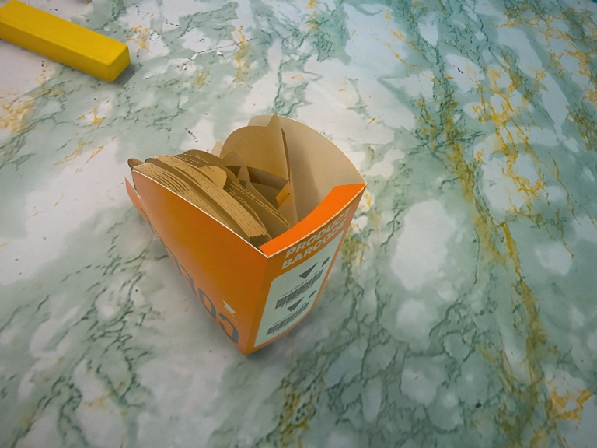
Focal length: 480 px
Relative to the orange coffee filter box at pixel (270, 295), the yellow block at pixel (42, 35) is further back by 14 centimetres.
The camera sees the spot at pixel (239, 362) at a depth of 25 centimetres.
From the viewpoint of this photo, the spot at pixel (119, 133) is 32 centimetres away.
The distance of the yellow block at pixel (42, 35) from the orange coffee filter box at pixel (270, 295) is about 27 centimetres.
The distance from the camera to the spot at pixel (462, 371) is 28 centimetres.
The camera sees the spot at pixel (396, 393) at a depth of 27 centimetres.
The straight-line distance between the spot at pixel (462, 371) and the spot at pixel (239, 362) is 13 centimetres.
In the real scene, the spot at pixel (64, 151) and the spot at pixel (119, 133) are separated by 4 centimetres, point to point.
